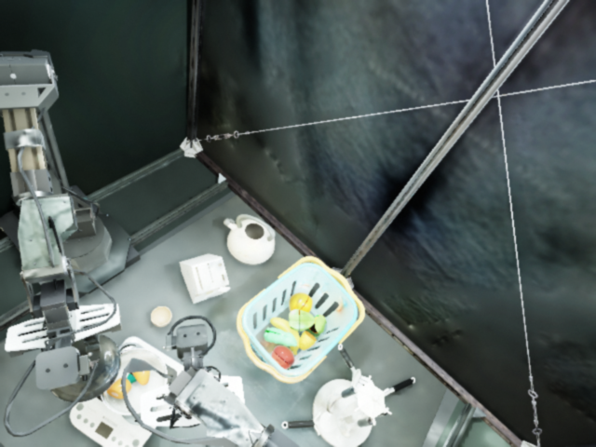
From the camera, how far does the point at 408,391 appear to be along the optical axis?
0.92 m

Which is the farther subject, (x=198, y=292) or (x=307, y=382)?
(x=307, y=382)

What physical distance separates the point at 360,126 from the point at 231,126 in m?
0.40

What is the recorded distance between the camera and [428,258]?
795mm

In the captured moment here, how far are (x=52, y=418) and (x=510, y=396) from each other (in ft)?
2.89

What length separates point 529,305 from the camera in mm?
697

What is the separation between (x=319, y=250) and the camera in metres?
1.04

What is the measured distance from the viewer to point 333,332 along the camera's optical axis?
865 mm

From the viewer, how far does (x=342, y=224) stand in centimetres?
91.9

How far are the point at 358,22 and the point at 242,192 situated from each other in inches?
23.77

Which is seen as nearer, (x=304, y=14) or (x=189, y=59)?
(x=304, y=14)

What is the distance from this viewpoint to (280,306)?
3.096ft

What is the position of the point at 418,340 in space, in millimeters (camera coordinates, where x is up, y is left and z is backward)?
(-297, -306, -971)

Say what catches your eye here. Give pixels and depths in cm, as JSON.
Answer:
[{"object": "toy eggshell", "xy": [159, 312], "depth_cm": 86.8}, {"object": "toy kettle", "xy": [253, 246], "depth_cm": 96.4}, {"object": "toy knife block", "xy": [207, 267], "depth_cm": 82.8}, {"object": "toy basket", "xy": [332, 284], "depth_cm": 89.2}]

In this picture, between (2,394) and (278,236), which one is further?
(278,236)

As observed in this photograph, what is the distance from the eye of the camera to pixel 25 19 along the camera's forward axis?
2.067 ft

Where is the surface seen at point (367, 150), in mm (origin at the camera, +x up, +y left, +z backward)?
(143, -136, -748)

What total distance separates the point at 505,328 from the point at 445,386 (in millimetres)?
277
